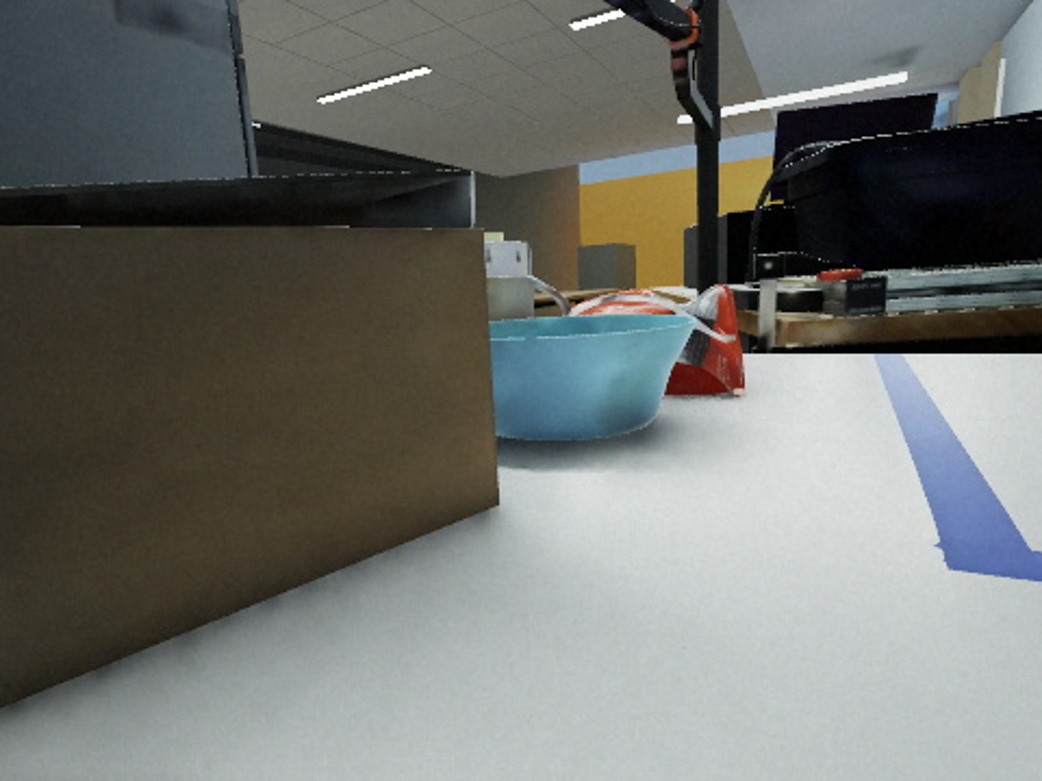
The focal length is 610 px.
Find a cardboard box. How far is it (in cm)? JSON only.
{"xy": [18, 346], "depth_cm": 15.2}
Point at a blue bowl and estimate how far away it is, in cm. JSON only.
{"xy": [621, 359], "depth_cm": 34.5}
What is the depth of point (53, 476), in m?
0.159
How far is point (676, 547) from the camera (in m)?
0.220
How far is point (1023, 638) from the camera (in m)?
0.156
